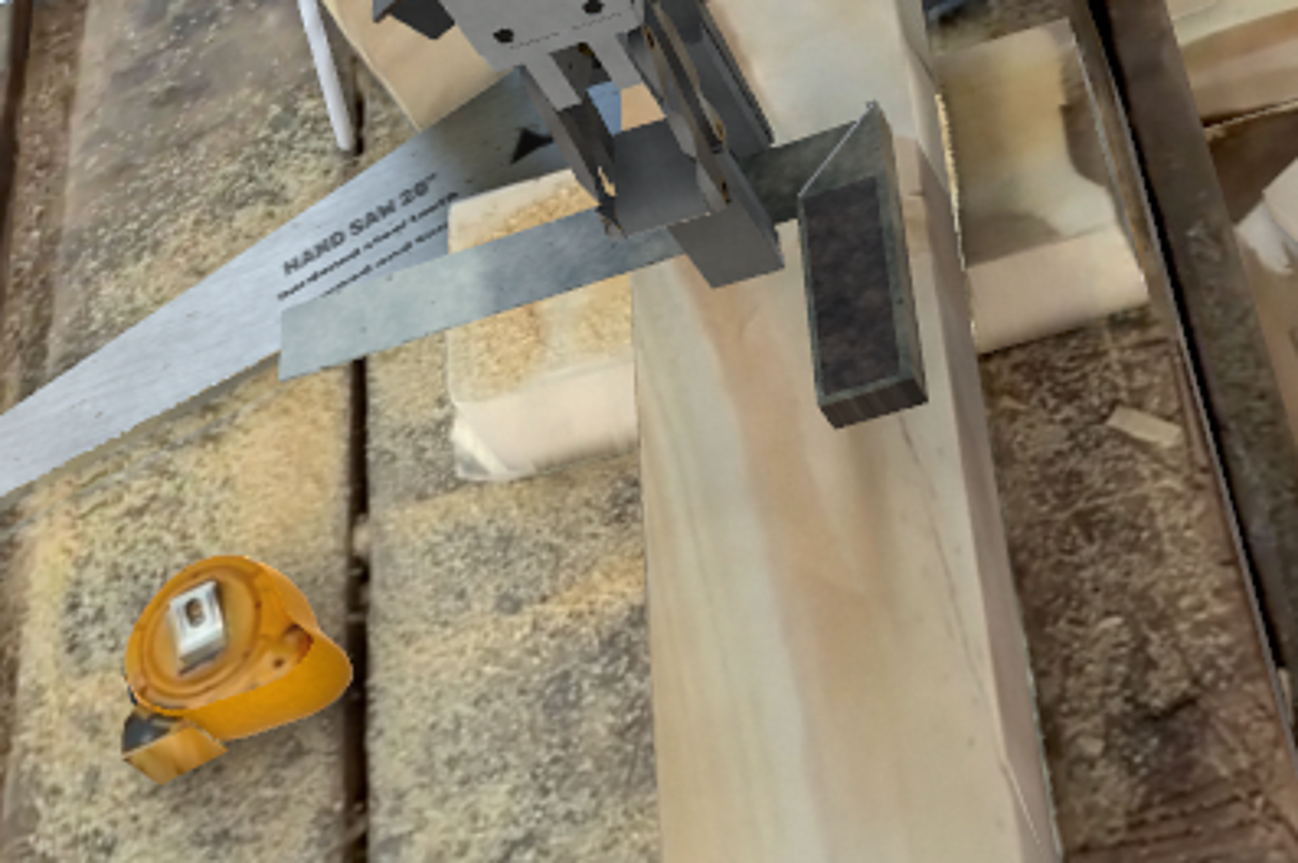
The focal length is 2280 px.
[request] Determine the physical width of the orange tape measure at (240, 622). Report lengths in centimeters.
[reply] 6.9 cm
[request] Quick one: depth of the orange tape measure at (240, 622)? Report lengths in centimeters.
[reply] 78.6 cm
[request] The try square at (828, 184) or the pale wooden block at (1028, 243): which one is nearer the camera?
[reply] The try square
